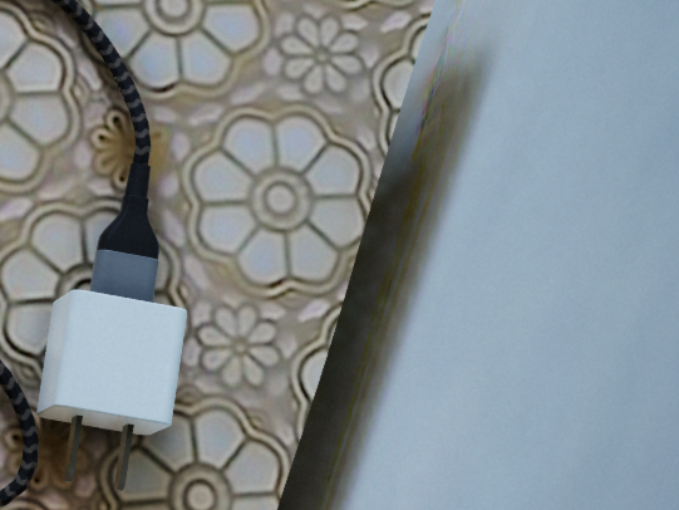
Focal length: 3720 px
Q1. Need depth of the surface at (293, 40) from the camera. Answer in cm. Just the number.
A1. 93.9

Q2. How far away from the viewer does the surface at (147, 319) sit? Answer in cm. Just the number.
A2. 88.7

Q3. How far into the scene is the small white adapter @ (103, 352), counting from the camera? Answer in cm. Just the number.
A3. 88.3

